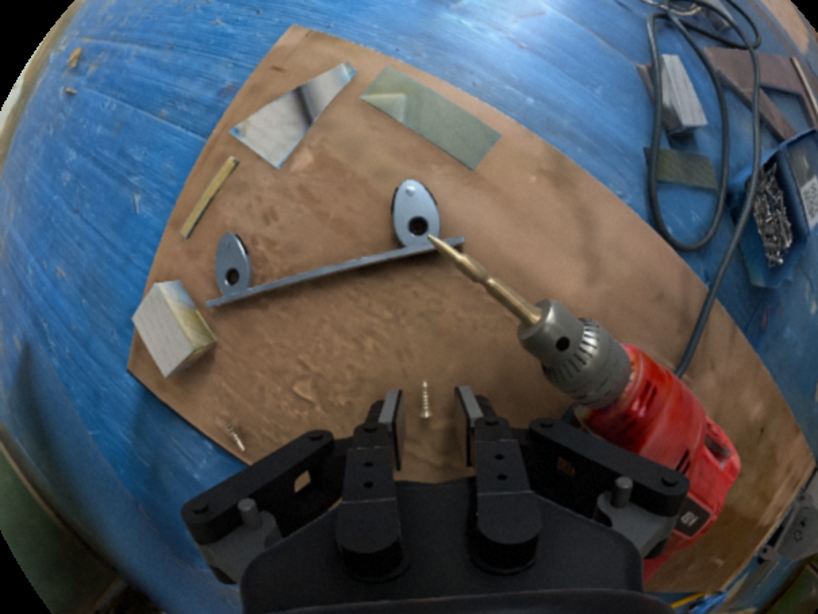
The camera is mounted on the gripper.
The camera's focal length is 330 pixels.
Forward distance along the gripper's axis, fingertips to the grey-green rectangular slab at (468, 135)?
1.4 cm.
How far must the fingertips go to be at the dark grey cord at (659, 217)?
(A) 18.2 cm
(B) 29.3 cm
A
How far is it from the fingertips to the blue screw box at (755, 256)?
(A) 27.0 cm
(B) 46.1 cm
A
In gripper-forward terms, how far away is the grey metal bracket from the tips?
(A) 2.2 cm
(B) 1.0 cm
B
fingers to the flat trapezoid at (275, 118) how far
(A) 4.0 cm
(B) 16.8 cm
(C) 10.4 cm
(D) 6.4 cm
B
How do I get my jaws over to pixel (711, 568)? Need all three directions.
(A) 35.0 cm right, 27.5 cm down, 1.8 cm forward
(B) 35.0 cm right, 27.5 cm up, 1.8 cm forward
(C) 35.0 cm left, 27.5 cm up, 1.8 cm forward
(D) 35.0 cm left, 27.5 cm down, 1.8 cm forward
A
Give the distance from the end effector fingertips to pixel (299, 317).
(A) 5.3 cm
(B) 16.9 cm
(C) 7.8 cm
(D) 11.5 cm
C
Is the grey-green rectangular slab at (468, 135) to the gripper's left or to its right?
(A) left
(B) right
B
